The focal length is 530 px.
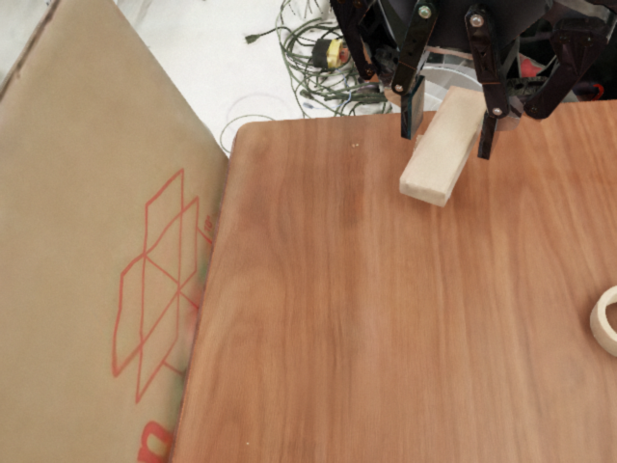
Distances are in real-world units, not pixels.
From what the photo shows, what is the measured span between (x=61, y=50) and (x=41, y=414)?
0.591ft

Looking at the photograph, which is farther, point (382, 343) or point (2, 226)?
point (382, 343)

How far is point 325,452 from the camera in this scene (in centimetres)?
28.5

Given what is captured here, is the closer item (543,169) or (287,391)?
(287,391)

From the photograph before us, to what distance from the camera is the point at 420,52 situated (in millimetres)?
276

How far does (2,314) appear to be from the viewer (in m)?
0.224

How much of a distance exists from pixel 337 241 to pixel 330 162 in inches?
2.82

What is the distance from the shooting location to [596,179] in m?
0.357

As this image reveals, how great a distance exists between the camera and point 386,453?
0.920 feet

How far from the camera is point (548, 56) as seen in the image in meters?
1.353

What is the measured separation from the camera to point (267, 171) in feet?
1.327

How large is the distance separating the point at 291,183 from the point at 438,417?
192mm

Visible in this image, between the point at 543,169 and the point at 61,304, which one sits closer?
the point at 61,304

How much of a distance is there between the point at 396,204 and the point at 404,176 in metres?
0.046

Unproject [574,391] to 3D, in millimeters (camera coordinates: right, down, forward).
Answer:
(142, 85, 284)

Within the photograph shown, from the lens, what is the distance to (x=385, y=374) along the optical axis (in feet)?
0.998

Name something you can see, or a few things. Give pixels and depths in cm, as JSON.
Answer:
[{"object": "light wooden ring", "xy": [600, 323], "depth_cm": 28.7}]

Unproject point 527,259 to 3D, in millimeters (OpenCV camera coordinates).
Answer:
(137, 18, 331)
